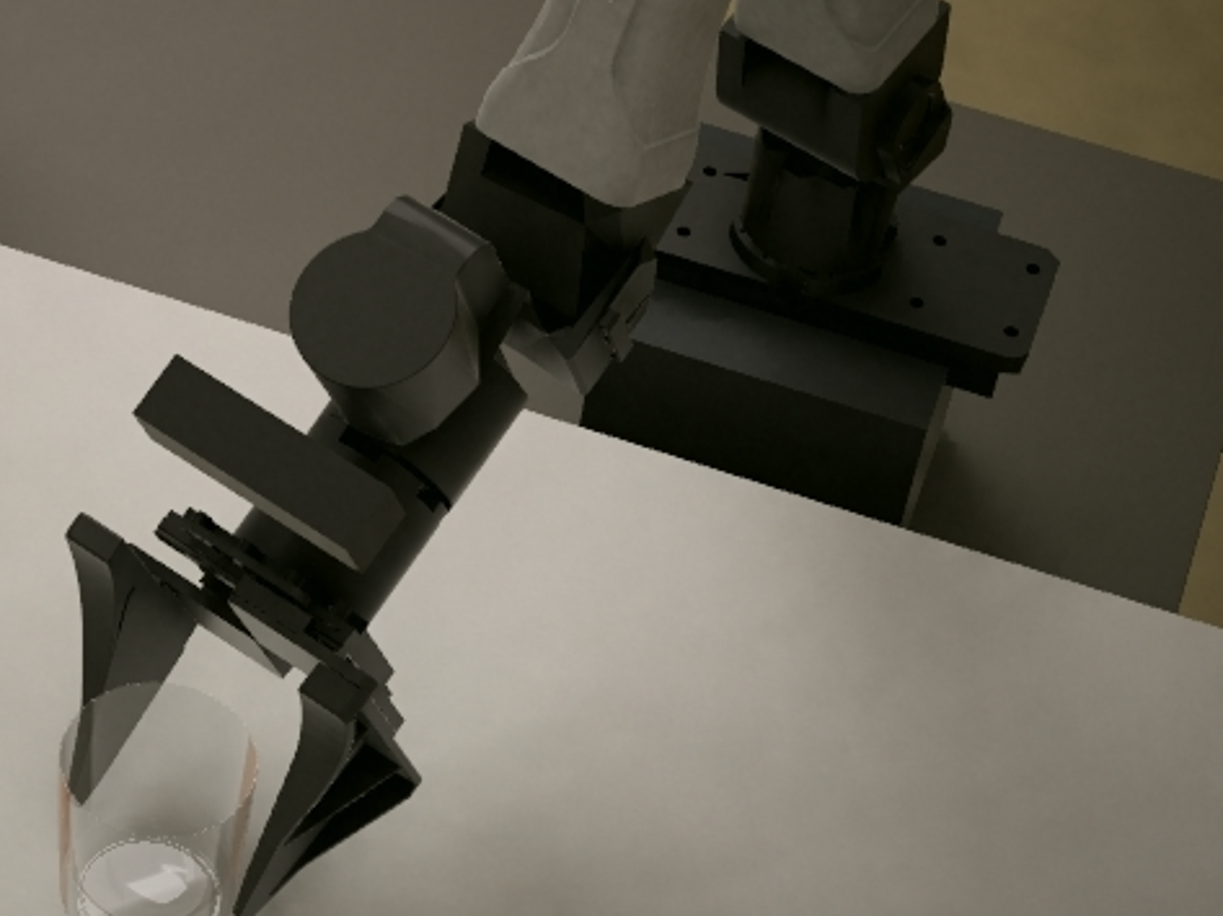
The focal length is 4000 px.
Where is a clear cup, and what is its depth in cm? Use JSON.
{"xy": [146, 749], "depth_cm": 142.3}
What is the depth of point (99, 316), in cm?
163.3
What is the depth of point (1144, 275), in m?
1.888
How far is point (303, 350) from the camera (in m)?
1.324
